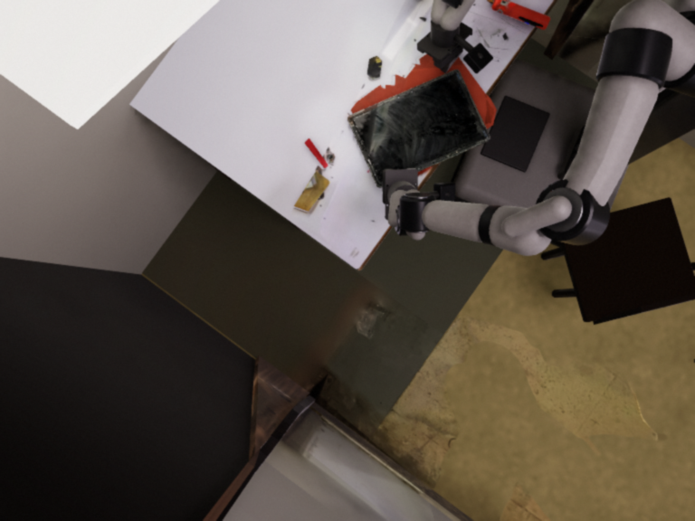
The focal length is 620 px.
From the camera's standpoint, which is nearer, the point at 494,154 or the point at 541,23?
the point at 541,23

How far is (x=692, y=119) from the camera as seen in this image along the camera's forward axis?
4.175 feet

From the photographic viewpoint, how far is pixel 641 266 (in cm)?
161.2

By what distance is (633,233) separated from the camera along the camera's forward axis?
161.8cm

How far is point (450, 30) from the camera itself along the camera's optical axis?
120.9 centimetres

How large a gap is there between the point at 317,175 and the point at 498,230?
0.52 meters

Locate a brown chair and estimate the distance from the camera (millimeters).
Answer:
(602,320), 1610 millimeters

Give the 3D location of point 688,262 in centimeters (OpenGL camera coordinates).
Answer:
(87.8, -0.6, -160.8)

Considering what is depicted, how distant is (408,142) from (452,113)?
0.11 meters

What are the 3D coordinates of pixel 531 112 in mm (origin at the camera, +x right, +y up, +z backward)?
(565, 454, -1914)

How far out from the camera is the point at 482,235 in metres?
0.97

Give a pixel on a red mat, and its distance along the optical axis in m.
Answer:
(413, 80), 1.360 m

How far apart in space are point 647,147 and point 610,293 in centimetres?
37.6

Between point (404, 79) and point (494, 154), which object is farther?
point (494, 154)

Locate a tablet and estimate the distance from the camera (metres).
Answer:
[441, 111], 1.344 metres

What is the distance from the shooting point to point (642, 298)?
1606mm

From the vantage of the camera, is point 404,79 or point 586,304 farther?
point 586,304

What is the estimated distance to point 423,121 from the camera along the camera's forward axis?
134.4cm

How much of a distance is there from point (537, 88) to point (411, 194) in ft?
3.43

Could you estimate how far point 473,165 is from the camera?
6.289 feet
